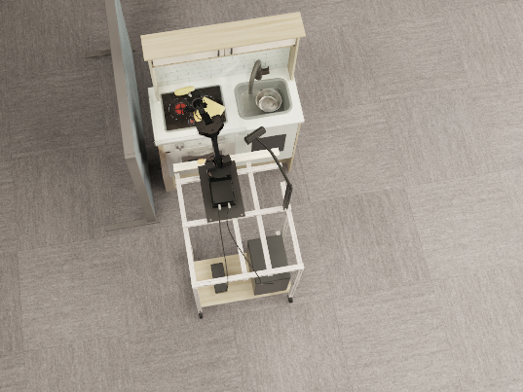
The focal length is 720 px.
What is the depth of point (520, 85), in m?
3.953
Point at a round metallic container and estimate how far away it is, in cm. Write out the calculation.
Position in the image: (270, 104)
Endpoints: (259, 91), (277, 109)
Apparent size = √((277 − 259)² + (109 − 91)²) = 25 px
True size ≈ 11.7 cm
Depth = focal length × true size / apparent size = 720 × 11.7 / 25 = 337.0 cm
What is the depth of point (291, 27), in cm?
284.6
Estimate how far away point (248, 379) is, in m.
3.370
